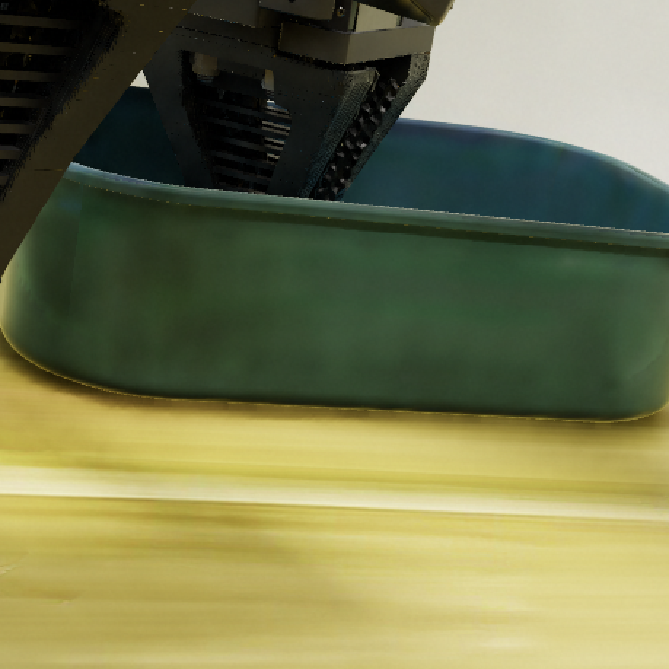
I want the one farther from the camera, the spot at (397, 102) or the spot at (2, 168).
the spot at (397, 102)
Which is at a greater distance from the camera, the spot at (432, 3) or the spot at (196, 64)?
the spot at (196, 64)
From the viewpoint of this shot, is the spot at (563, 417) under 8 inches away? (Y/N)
N
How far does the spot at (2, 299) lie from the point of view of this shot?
19 inches
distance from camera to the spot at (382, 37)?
19 inches
